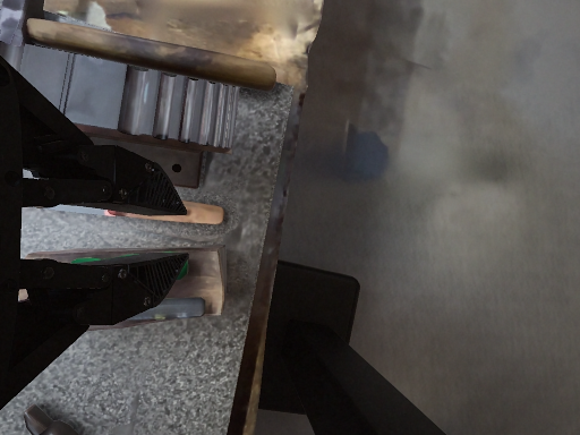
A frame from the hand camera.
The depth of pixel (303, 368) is 0.848 meters.
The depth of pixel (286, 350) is 1.063 meters.
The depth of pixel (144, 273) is 0.140 meters.
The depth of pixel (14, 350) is 0.087 meters.
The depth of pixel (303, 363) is 0.860 meters.
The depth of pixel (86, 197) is 0.105 meters.
